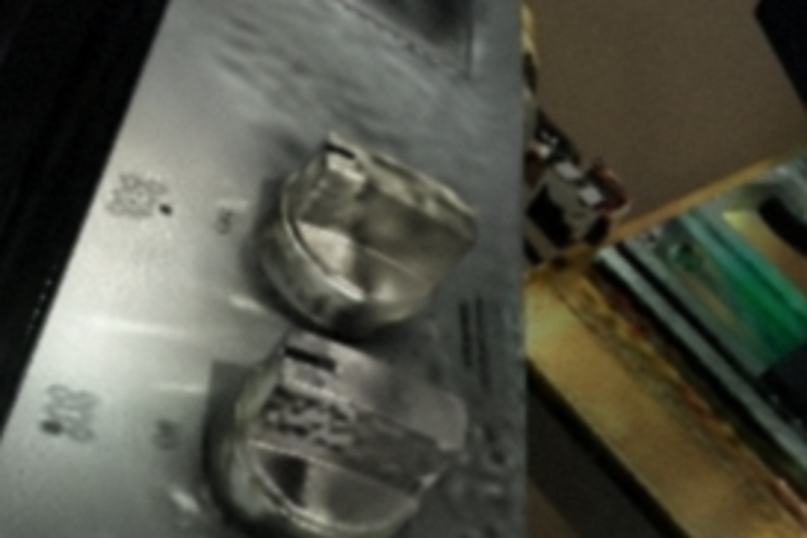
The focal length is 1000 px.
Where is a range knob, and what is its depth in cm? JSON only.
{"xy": [353, 270], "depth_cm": 26.3}
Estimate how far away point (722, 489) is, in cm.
56.3
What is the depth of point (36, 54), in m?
0.251
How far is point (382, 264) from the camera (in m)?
0.270
